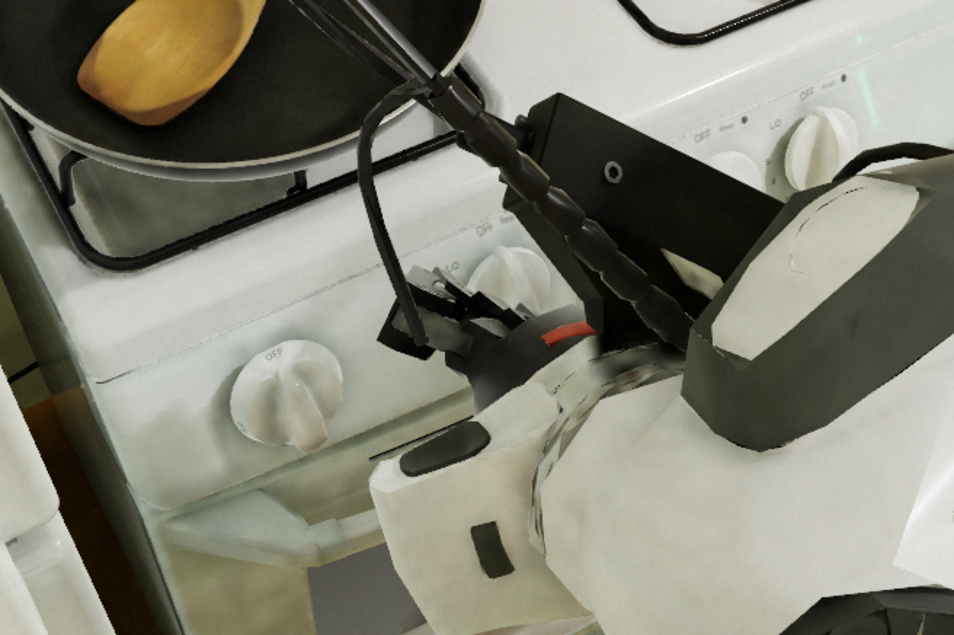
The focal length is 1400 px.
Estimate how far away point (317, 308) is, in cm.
71.4
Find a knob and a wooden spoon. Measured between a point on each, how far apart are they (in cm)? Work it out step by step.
Knob: pixel (263, 400), depth ~ 69.8 cm
Wooden spoon: pixel (185, 32), depth ~ 71.8 cm
Gap across the image ~ 19.3 cm
Depth gap = 71.8 - 69.8 = 2.0 cm
Straight-line distance = sqrt(gap across the image**2 + depth gap**2) = sqrt(19.3**2 + 2.0**2) = 19.4 cm
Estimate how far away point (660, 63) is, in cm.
76.7
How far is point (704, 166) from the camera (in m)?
0.475
